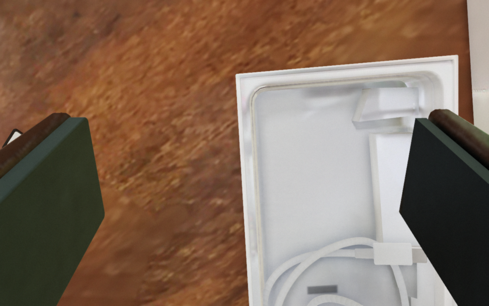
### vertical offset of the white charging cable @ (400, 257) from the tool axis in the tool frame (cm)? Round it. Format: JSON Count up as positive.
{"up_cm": -9}

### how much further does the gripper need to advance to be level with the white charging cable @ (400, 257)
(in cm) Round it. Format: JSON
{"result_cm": 8}

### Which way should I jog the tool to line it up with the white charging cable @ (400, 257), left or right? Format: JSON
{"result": "right"}

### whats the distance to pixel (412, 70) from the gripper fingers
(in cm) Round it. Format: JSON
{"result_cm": 12}

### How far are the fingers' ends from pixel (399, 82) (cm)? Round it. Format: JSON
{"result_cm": 15}

